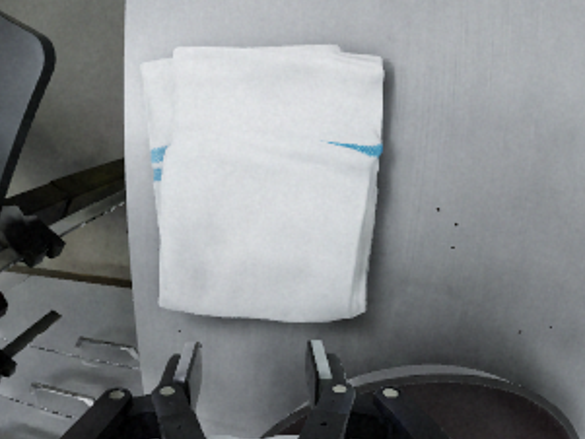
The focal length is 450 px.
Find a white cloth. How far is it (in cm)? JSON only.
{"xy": [263, 208], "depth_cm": 28.9}
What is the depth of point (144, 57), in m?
0.291
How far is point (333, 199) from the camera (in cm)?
27.9
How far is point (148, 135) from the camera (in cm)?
31.1
